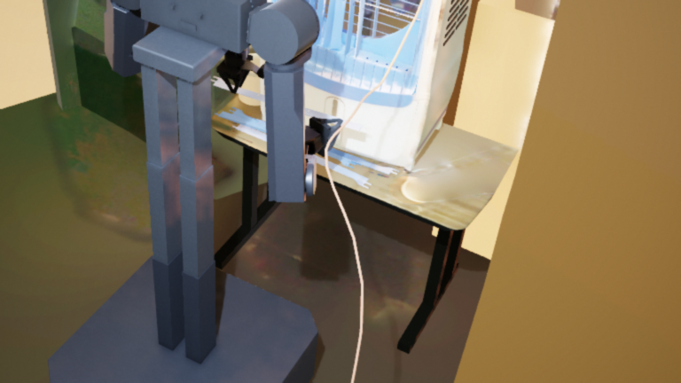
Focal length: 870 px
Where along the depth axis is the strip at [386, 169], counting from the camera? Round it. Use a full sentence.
The strip at [386, 169] appears at a camera distance of 9 feet.
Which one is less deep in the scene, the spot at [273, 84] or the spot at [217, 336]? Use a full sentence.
Of the spot at [273, 84] and the spot at [217, 336], the shallower in depth is the spot at [273, 84].
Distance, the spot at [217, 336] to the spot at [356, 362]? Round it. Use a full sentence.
The distance separating the spot at [217, 336] and the spot at [356, 362] is roughly 2 feet.
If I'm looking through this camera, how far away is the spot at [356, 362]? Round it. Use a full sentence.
The picture puts the spot at [356, 362] at a depth of 7 feet.
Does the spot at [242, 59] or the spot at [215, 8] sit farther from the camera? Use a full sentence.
Between the spot at [242, 59] and the spot at [215, 8], the more distant from the lens is the spot at [242, 59].
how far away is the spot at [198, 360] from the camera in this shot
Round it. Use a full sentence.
The spot at [198, 360] is at a depth of 8 feet.
